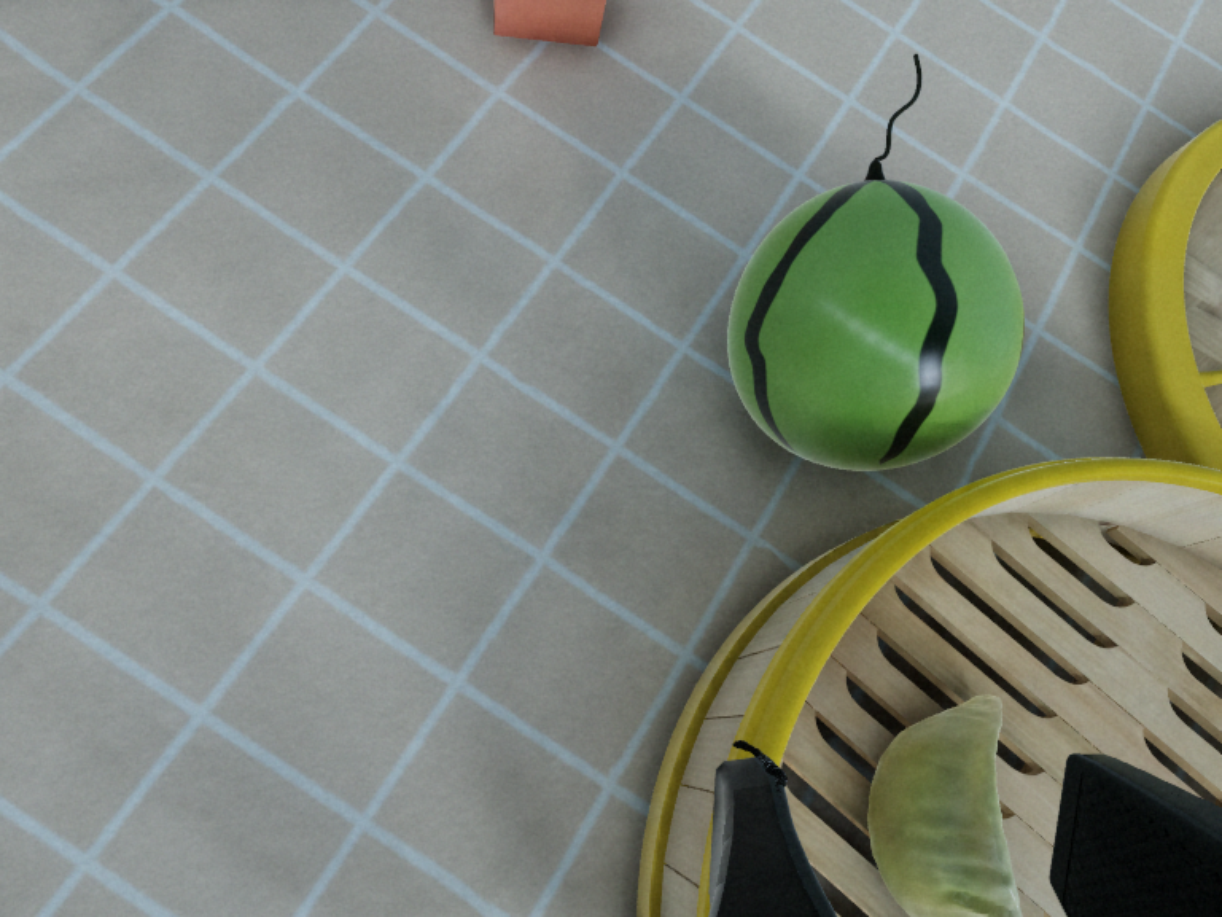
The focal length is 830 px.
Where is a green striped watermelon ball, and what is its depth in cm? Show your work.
Position in the image: (844, 347)
Opposite edges: (797, 208), (1011, 383)
Apparent size = √((1011 - 797)² + (383 - 208)²) = 276 px
Physical size ≈ 6.7 cm
Distance = focal length · physical size / apparent size = 830 · 6.7 / 276 = 20.1 cm
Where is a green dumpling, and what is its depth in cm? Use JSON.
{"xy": [947, 761], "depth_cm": 18.6}
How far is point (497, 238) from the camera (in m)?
0.255
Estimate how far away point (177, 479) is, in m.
0.218
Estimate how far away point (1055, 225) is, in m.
0.293
